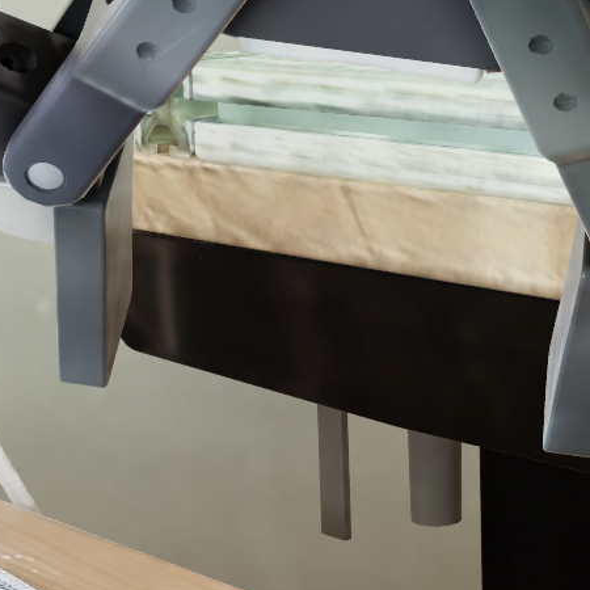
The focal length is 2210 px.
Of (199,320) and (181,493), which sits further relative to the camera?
(181,493)

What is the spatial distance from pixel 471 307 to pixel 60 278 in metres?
0.468

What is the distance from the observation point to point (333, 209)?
80.1cm

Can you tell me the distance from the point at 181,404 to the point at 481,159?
67.8cm

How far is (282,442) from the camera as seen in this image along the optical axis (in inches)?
57.09

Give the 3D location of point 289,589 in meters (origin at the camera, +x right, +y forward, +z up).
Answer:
(-0.004, 1.469, -0.195)

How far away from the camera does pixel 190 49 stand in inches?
10.30

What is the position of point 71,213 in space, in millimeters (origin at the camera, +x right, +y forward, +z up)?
(-30, 294, 11)

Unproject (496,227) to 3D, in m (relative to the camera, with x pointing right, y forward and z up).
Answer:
(0.067, 0.738, 0.023)

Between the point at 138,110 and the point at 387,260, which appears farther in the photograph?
the point at 387,260

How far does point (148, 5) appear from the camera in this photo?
258mm

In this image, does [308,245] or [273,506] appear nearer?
[308,245]

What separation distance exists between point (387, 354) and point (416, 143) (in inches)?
3.17

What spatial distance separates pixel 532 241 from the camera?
72.5cm

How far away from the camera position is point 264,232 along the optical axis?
0.834m

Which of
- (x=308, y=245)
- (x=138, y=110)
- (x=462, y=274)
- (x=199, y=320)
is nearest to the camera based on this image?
(x=138, y=110)

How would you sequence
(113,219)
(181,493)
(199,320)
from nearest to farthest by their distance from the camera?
(113,219), (199,320), (181,493)

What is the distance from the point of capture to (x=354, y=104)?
2.584ft

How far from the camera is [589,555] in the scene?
2.431 feet

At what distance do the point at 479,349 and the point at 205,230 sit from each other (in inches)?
5.80

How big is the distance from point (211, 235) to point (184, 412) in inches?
21.59

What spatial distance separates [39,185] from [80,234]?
0.012 meters

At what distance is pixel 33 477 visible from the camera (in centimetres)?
133.4
